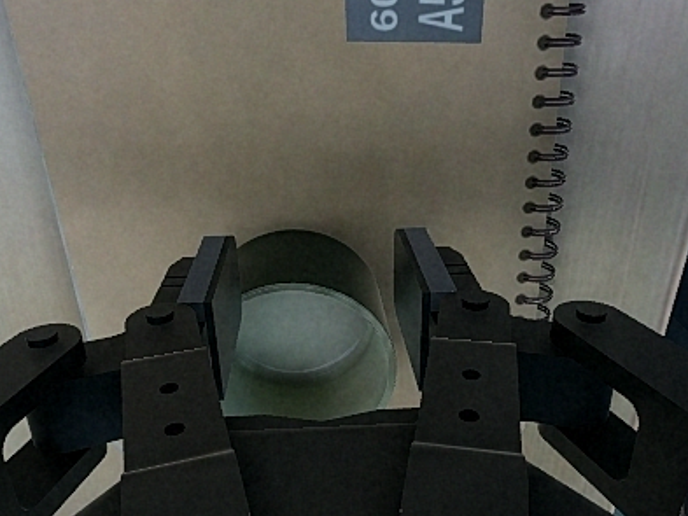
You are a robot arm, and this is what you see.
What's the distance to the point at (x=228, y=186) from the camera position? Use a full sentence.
The camera's distance to the point at (x=228, y=186) comes out to 199 millimeters.
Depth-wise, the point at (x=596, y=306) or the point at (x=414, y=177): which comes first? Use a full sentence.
Of the point at (x=596, y=306) and the point at (x=414, y=177), the shallower in depth is the point at (x=596, y=306).
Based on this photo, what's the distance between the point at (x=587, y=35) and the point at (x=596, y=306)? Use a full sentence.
The Euclidean distance from the point at (x=587, y=35) to the point at (x=596, y=306) measures 118 millimeters.
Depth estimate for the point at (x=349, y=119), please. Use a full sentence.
The distance between the lens and the point at (x=349, y=119) is 193 millimeters.
